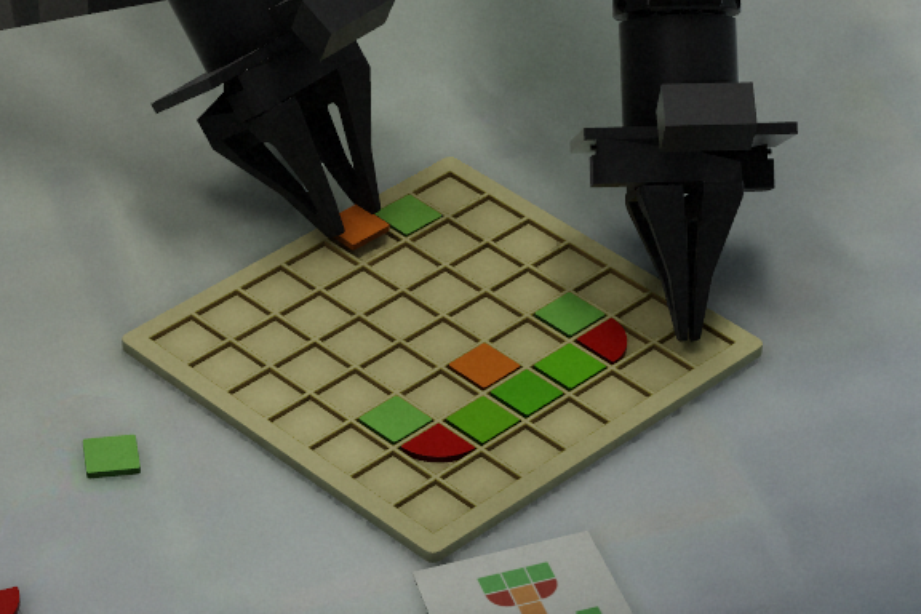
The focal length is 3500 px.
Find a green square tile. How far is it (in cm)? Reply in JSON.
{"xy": [123, 446], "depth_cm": 163.2}
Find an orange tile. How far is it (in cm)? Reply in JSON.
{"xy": [477, 363], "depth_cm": 167.6}
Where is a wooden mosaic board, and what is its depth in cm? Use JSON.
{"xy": [334, 362], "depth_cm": 168.4}
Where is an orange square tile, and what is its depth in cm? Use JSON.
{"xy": [362, 231], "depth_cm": 175.1}
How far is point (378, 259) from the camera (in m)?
1.746
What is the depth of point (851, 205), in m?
1.795
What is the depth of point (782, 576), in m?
1.569
